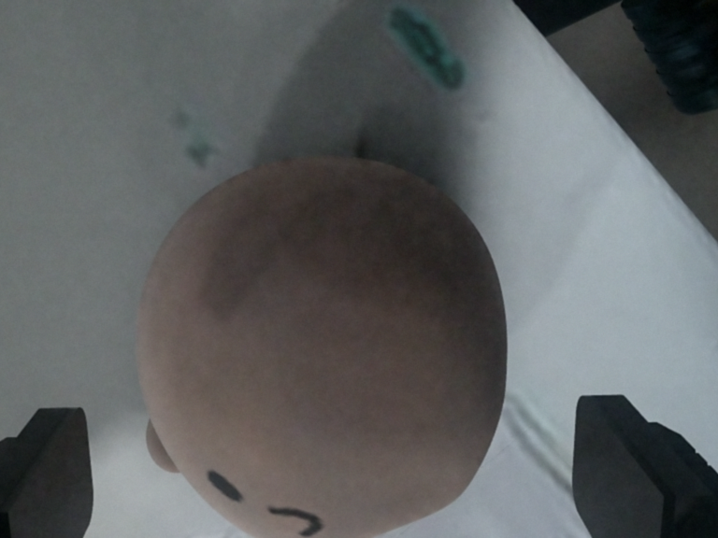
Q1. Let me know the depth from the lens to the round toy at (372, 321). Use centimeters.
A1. ~16.6 cm

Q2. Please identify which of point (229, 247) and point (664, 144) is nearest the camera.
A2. point (229, 247)

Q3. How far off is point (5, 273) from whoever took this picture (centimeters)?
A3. ~23.7 cm

